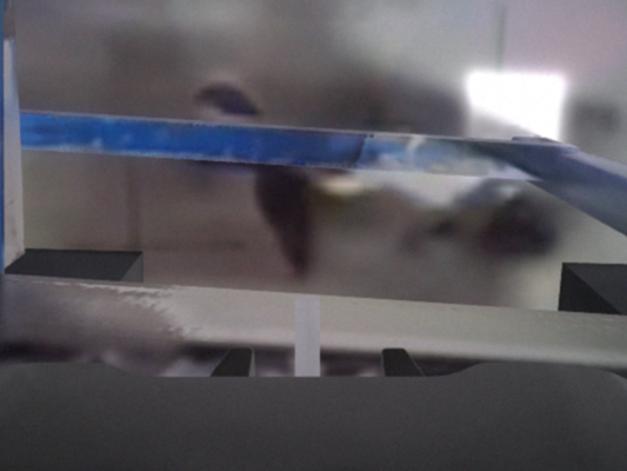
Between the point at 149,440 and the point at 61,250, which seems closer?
the point at 149,440

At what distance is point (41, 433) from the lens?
0.040 metres

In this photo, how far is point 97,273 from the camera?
0.901 m

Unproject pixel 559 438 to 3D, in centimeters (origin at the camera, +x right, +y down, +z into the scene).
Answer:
(1.1, 0.9, 3.9)

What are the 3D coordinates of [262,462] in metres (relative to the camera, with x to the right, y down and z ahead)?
(-0.002, 0.010, 0.037)

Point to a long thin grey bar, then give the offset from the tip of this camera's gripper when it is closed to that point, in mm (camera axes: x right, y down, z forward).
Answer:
(312,364), offset (-1, 1, 16)

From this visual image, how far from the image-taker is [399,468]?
36mm

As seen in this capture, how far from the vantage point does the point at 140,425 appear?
0.132 feet

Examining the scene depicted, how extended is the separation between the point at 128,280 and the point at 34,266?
0.099 metres

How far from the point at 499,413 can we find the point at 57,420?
21 mm

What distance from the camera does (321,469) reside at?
1.43 inches

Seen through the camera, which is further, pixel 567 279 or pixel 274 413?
pixel 567 279

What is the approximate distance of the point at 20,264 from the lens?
0.929 meters

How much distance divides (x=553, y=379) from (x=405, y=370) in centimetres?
10.3

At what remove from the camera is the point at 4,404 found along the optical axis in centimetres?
4.3

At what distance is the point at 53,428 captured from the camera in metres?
0.040

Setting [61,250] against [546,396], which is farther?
[61,250]
